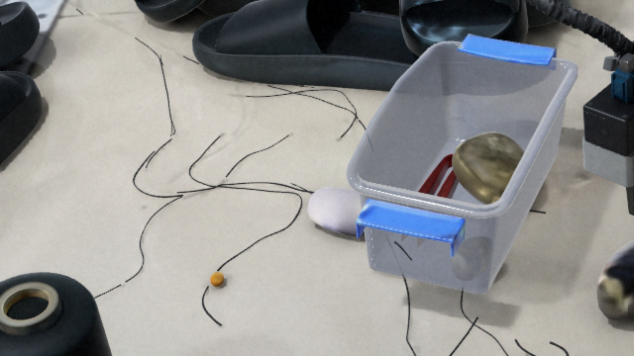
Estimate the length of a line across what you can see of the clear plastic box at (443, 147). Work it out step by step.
Real size ≈ 13.0 cm
Edges: (374, 114), (537, 194)
Apparent size = √((537 − 374)² + (194 − 114)²) = 182 px
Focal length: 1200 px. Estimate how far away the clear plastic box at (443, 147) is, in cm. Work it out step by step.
Depth = focal length × real size ÷ apparent size = 1200 × 13.0 ÷ 182 = 85.7 cm
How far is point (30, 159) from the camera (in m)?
0.978
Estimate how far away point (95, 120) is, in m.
1.020
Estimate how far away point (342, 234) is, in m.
0.858
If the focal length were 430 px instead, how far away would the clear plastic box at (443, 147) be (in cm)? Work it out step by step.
Depth = focal length × real size ÷ apparent size = 430 × 13.0 ÷ 182 = 30.7 cm
